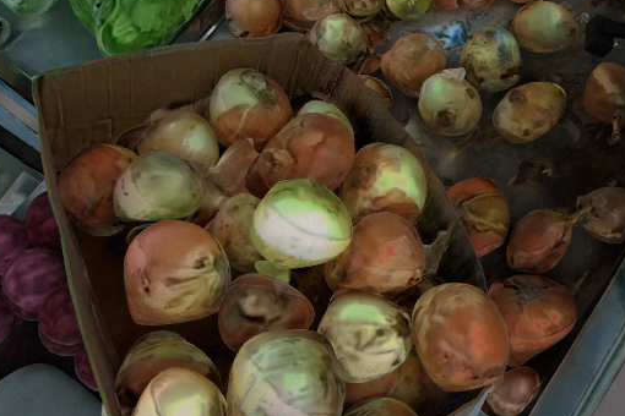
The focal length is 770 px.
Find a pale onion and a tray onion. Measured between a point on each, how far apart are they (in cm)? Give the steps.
Pale onion: at (295, 229), depth: about 68.4 cm
Tray onion: at (552, 231), depth: about 94.1 cm
Difference across the image: about 28.2 cm
Depth difference = 94.1 - 68.4 = 25.7 cm
Distance = sqrt(difference across the image^2 + depth difference^2) = sqrt(28.2^2 + 25.7^2) = 38.2 cm
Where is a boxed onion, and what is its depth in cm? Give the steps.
Location: (352, 332)
Edge pixels: (344, 288), (390, 371)
Span in pixels = sqrt((390 - 344)^2 + (371 - 288)^2) = 95 px
Real span: about 8.9 cm
Depth = focal length * real span / span in pixels = 770 * 8.9 / 95 = 72.1 cm
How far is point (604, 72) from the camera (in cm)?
101.2
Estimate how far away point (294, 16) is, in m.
1.21
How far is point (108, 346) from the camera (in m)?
0.75
